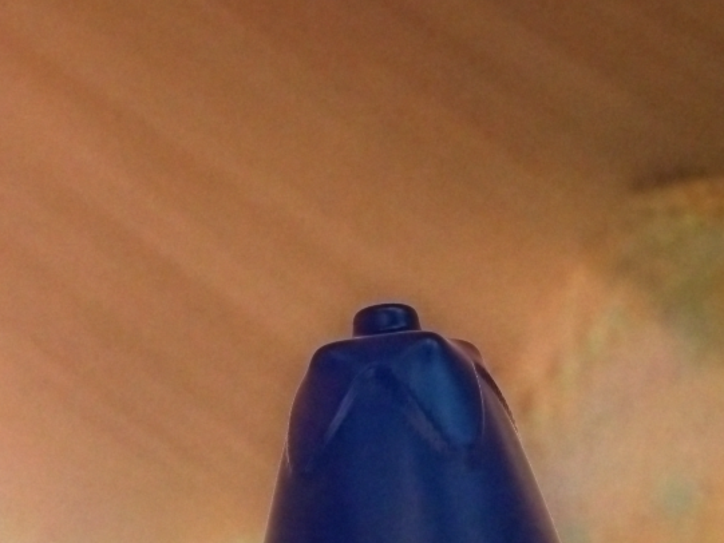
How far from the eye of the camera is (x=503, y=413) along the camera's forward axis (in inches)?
2.82

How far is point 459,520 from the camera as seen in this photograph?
6.0 cm

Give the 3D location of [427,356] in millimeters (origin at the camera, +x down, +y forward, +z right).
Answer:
(8, 68, 6)

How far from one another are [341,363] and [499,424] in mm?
16

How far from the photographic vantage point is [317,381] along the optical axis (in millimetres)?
70

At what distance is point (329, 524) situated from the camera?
2.43 inches

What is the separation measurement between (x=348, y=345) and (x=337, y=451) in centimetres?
1.1

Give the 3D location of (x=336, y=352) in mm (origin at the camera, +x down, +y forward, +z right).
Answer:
(8, 70, -2)

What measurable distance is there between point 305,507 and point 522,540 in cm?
1.9

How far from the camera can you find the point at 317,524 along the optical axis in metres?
0.062

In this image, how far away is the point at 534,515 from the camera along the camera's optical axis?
0.065 metres

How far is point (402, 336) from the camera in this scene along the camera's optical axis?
70 mm

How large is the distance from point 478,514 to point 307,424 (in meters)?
0.018

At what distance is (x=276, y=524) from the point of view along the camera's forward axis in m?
0.067

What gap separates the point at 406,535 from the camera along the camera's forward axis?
0.059m

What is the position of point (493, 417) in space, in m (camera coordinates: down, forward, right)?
(0.014, 0.068, 0.012)
